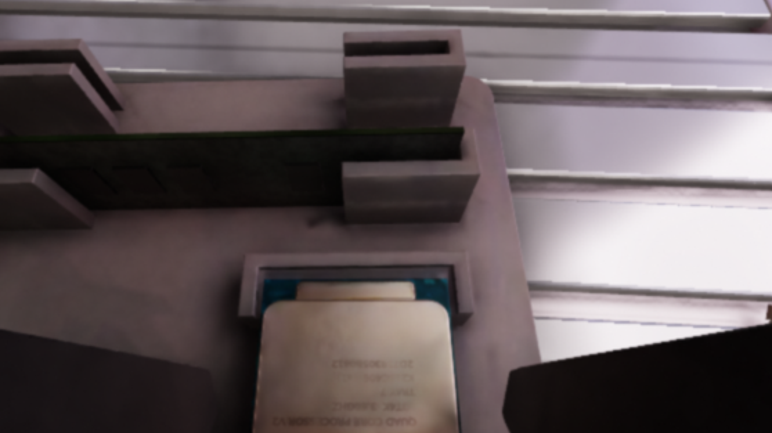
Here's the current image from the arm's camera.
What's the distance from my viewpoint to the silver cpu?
3.5 in
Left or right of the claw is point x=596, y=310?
Right
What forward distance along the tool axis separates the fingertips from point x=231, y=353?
0.9 in
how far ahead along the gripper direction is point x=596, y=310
1.7 in
